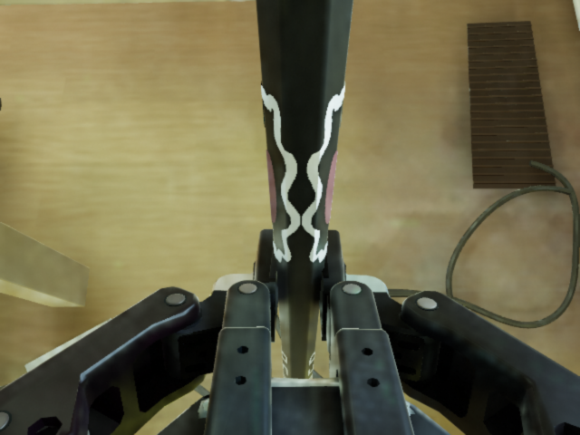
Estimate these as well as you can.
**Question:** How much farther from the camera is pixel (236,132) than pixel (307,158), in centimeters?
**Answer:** Pixel (236,132) sits 75.9 centimetres further back.

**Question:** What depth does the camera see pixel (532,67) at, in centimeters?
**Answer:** About 87.8 centimetres from the camera.

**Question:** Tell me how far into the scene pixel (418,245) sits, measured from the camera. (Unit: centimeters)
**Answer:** Depth: 78.6 centimetres.

